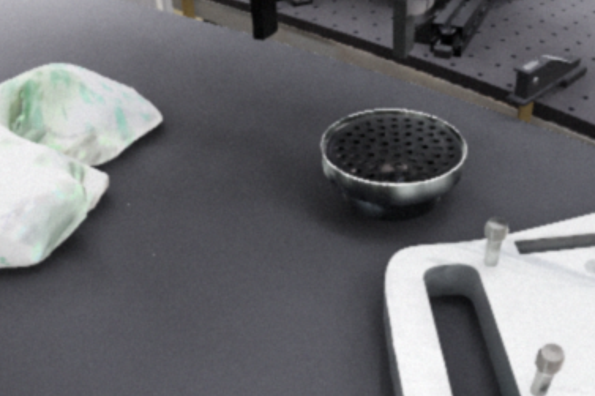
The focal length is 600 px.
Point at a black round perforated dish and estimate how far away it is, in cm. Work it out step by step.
Location: (414, 174)
Edges: (323, 164), (464, 164)
Size in pixels = 464 - 323 = 141 px
Actual size: about 8.2 cm
Distance = focal length * actual size / size in pixels = 600 * 8.2 / 141 = 34.9 cm
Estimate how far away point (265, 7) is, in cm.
36.7
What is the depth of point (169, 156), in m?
0.43
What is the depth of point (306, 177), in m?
0.40
